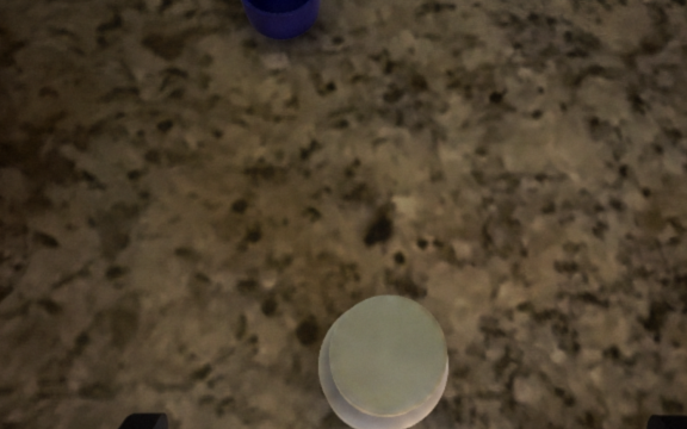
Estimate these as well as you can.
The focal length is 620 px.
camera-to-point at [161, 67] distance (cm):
23.2
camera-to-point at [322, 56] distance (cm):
23.3
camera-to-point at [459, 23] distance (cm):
23.7
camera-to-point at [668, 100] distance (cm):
22.4
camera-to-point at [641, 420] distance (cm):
18.6
